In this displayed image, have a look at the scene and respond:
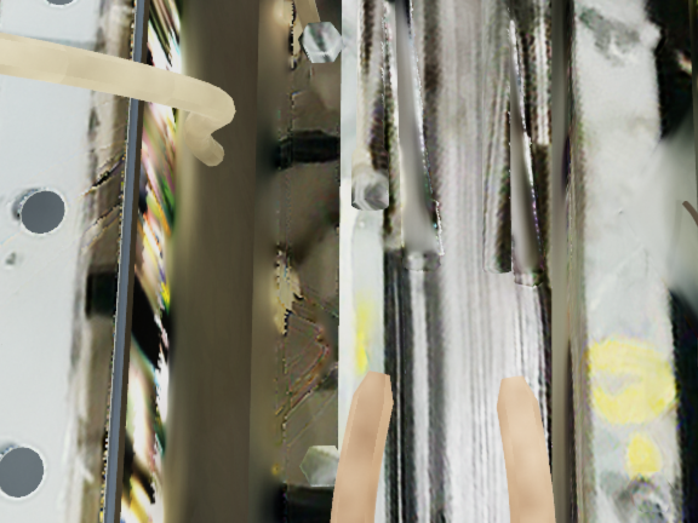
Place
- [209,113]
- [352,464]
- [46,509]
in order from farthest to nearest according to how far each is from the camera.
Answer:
[209,113], [46,509], [352,464]

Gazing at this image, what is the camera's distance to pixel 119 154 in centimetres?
26.7

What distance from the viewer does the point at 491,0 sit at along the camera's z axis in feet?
1.150

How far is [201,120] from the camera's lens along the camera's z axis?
291 millimetres

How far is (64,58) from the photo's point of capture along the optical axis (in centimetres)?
22.0

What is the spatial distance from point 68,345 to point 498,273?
17.0 centimetres

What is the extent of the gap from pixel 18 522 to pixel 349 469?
106 mm

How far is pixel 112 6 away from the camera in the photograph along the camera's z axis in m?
0.280

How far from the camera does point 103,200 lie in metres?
0.264

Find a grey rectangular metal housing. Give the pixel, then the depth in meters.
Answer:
[70, 276], 0.259 meters

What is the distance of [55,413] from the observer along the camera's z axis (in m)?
0.249

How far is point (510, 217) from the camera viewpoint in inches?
13.03

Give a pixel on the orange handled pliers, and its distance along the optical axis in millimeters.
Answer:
(377,408), 213 millimeters

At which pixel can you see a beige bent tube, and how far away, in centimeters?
(84, 65), 22.4 centimeters

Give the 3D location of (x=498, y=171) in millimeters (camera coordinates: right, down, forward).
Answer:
(62, -37, 332)

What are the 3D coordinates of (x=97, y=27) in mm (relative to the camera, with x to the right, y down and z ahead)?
(-86, -80, 279)

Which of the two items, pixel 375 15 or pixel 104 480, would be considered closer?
pixel 104 480

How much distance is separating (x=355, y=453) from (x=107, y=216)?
0.115 meters

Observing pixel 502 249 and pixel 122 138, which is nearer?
pixel 122 138
